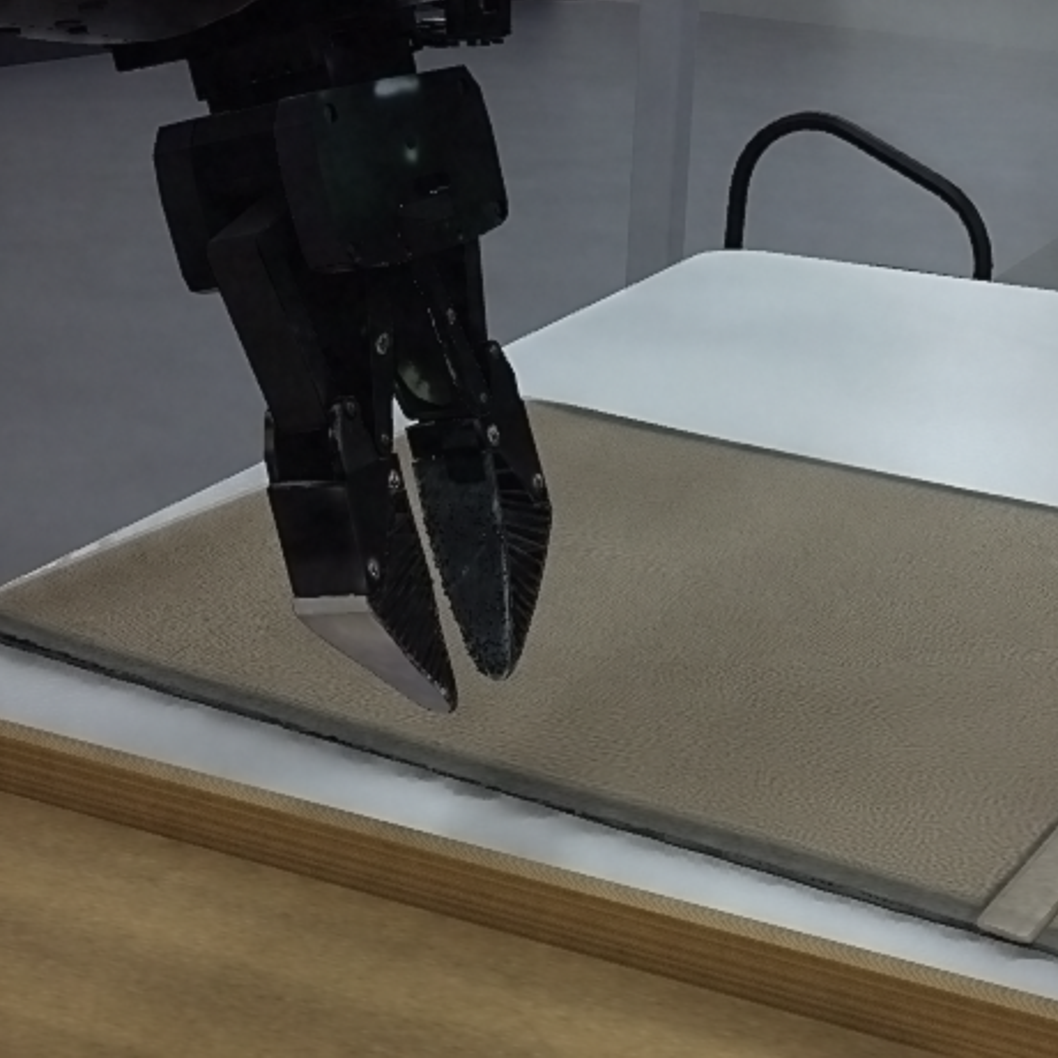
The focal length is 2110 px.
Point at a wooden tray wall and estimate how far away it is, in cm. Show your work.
Location: (463, 882)
Edges: (548, 944), (568, 869)
Span in pixels = sqrt((568 - 548)^2 + (944 - 869)^2) = 78 px
True span: about 1.9 cm
Depth = focal length * true span / span in pixels = 2110 * 1.9 / 78 = 51.4 cm
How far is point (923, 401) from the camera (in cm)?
102.1
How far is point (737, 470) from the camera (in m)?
0.889
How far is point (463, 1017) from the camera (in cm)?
48.3
